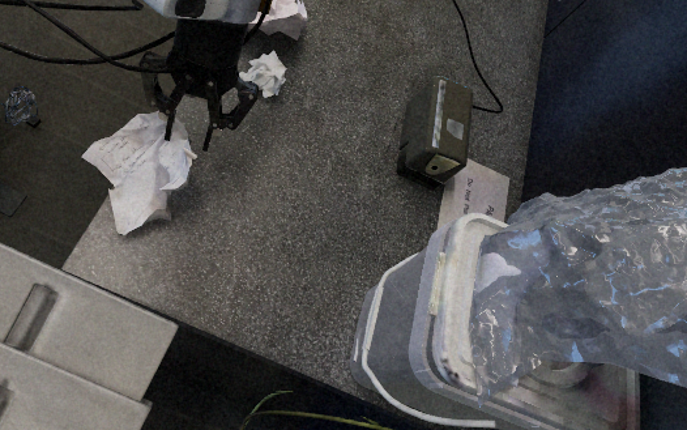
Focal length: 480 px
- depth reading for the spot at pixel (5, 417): 49.6 cm
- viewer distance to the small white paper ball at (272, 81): 76.9 cm
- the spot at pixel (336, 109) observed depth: 83.2 cm
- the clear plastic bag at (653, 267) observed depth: 40.7 cm
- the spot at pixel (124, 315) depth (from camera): 52.3 cm
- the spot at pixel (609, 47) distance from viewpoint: 88.3 cm
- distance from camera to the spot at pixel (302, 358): 65.1 cm
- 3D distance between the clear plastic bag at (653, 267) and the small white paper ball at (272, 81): 57.1 cm
